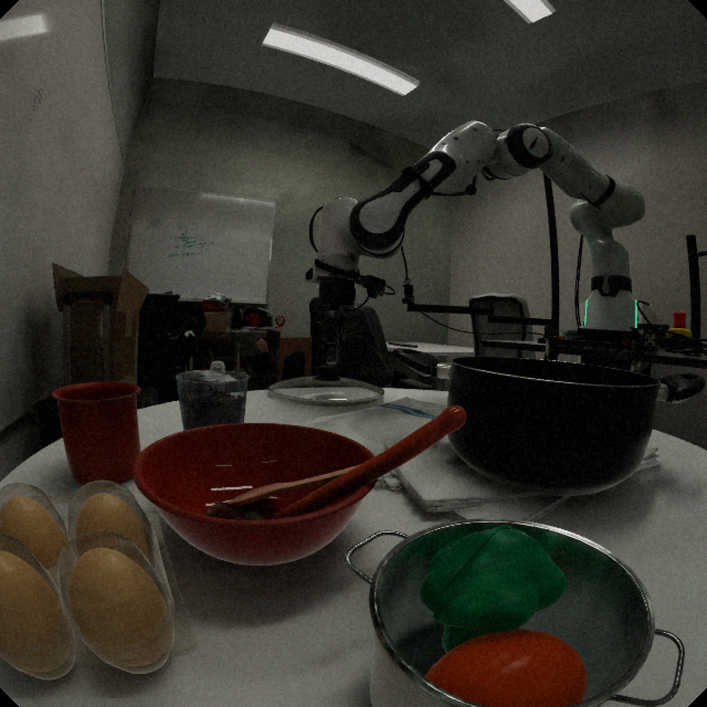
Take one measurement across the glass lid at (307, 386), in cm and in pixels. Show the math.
True size ≈ 23.0 cm
Edges: (269, 386), (377, 386)
Apparent size = 377 − 269 = 108 px
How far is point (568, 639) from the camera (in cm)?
8.5
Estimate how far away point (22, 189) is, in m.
0.552
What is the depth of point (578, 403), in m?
0.213
